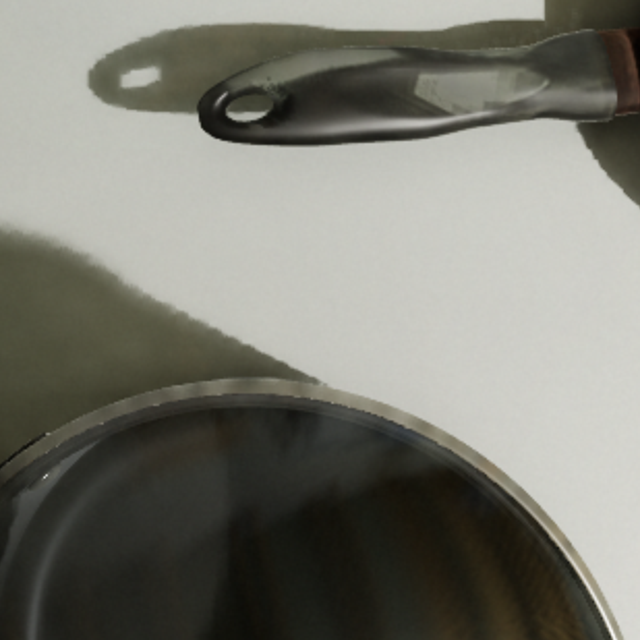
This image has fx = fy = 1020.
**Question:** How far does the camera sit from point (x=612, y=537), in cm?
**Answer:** 39.3

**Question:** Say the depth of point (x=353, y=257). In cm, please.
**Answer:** 38.9

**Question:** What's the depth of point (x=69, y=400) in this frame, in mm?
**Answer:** 377

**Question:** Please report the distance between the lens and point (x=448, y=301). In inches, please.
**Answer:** 15.4

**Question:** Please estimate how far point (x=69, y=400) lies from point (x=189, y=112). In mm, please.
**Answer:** 118

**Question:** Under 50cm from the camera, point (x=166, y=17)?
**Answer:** Yes

